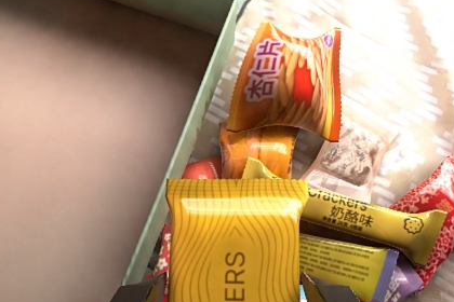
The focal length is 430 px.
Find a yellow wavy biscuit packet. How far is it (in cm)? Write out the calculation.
Location: (245, 230)
Edges: (168, 278), (299, 278)
Size in pixels = 299 - 168 = 131 px
Real size ≈ 5.4 cm
Distance = focal length * real size / size in pixels = 430 * 5.4 / 131 = 17.7 cm
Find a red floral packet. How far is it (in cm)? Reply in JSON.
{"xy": [453, 178], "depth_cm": 28.3}
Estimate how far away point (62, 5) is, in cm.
32.2
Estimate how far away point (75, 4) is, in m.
0.323
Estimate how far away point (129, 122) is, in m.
0.296
